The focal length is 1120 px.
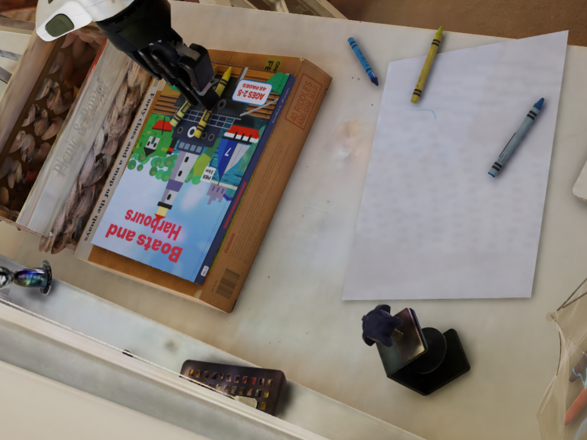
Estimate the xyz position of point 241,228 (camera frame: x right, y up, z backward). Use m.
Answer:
(-0.057, -0.009, -1.238)

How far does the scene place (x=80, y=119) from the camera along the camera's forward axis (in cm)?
138.0

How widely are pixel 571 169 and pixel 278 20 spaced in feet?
1.606

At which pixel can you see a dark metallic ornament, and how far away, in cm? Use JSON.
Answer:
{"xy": [33, 275], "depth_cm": 133.7}

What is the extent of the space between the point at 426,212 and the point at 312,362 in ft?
0.633

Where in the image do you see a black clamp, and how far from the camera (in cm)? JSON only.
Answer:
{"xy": [404, 335], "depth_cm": 100.0}

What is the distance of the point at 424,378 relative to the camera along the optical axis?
1.053 m

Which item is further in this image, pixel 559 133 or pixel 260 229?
pixel 260 229

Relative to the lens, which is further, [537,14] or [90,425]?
[537,14]

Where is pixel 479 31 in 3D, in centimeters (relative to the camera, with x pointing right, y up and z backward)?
(44.1, 44.8, -267.1)

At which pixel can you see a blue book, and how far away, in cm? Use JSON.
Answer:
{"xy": [160, 225], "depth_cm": 128.7}

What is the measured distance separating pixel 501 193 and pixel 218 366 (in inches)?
12.71

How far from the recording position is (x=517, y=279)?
1036 millimetres

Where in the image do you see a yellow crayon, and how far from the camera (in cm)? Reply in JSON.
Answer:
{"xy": [439, 32], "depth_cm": 121.0}

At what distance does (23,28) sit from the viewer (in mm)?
2467

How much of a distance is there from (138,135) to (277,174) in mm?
228

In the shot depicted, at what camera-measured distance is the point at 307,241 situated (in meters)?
1.223

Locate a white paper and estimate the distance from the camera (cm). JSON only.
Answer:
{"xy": [412, 220], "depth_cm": 114.0}

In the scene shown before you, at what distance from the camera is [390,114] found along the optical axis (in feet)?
3.992

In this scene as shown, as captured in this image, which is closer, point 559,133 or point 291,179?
point 559,133

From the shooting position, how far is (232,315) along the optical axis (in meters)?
1.250

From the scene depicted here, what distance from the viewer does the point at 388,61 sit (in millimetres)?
1252
